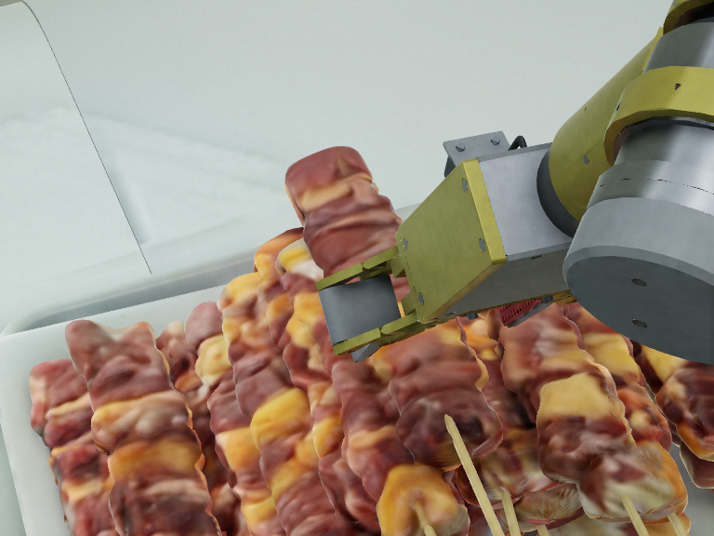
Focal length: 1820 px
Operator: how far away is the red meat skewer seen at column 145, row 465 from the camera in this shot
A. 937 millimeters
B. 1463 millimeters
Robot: A
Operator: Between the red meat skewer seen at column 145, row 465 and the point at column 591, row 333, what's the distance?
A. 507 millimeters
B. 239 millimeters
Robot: B
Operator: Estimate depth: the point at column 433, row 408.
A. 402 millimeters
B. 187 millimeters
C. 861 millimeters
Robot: C
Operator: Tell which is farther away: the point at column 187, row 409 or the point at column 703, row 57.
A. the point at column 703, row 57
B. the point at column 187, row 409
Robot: B
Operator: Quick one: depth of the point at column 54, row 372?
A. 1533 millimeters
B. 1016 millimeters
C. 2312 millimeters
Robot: B
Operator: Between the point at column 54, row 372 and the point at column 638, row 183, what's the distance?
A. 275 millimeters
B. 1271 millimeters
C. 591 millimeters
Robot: C
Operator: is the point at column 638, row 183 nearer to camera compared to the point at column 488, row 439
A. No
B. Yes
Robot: B
